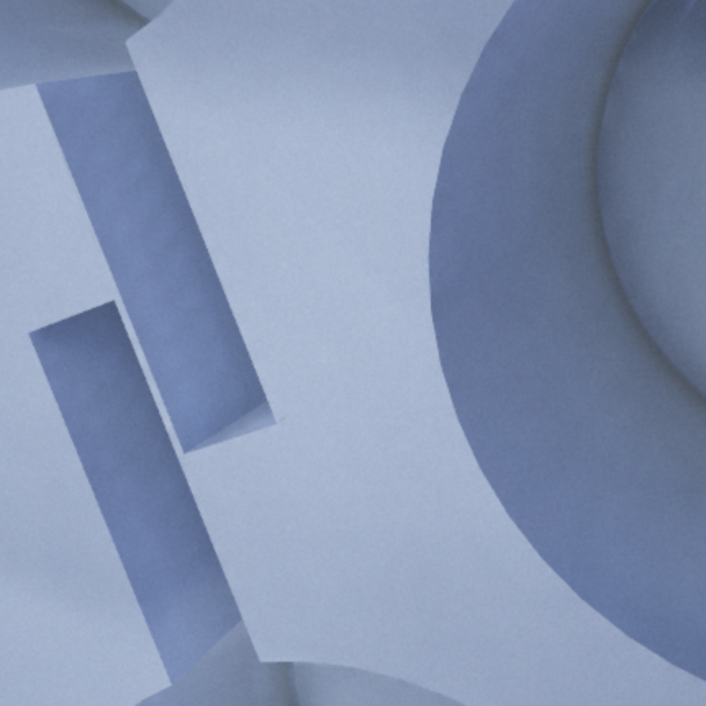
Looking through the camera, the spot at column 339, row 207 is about 9 centimetres away.
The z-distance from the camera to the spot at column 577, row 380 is 12 centimetres.
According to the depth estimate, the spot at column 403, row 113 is 9 centimetres from the camera.
